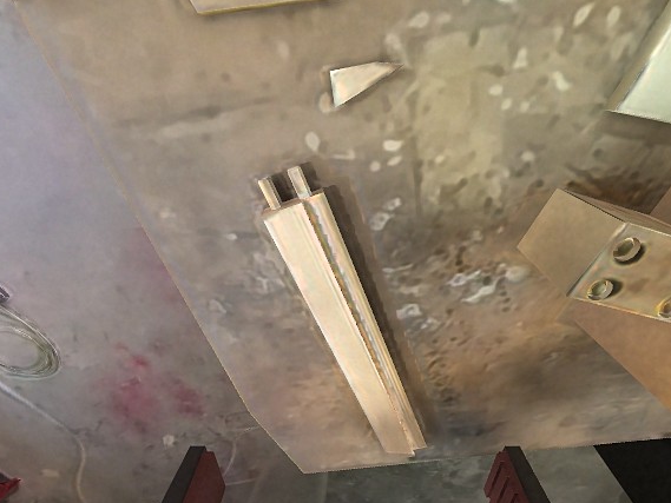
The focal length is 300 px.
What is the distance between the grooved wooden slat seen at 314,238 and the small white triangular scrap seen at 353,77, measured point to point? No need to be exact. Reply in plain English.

The vector from the grooved wooden slat seen at 314,238 to the small white triangular scrap seen at 353,77 has a length of 4 in.

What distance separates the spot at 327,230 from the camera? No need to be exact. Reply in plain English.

Along the camera's viewing axis, the spot at 327,230 is 8 in out.

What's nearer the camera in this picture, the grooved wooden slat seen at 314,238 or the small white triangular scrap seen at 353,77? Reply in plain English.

The nearer to the camera, of the grooved wooden slat seen at 314,238 and the small white triangular scrap seen at 353,77, is the small white triangular scrap.

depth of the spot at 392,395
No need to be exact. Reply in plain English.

Looking through the camera, the spot at 392,395 is about 11 in away.

